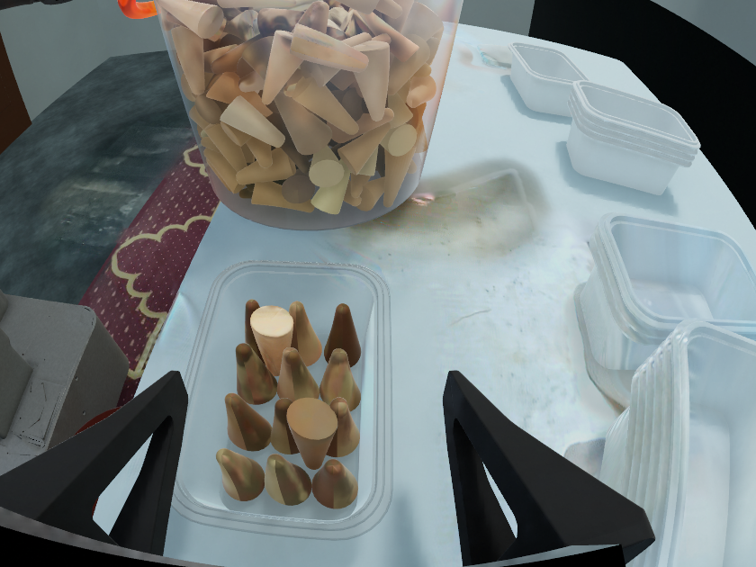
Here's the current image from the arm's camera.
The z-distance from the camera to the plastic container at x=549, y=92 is 36.3 centimeters.
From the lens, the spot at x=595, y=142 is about 28.1 centimeters away.
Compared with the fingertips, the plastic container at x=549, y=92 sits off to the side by 21.1 centimeters to the right.
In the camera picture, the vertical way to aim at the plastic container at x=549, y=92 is up.
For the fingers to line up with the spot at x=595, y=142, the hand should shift 20.4 centimeters to the right.
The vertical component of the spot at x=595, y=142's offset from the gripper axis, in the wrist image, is 3.3 centimeters up.
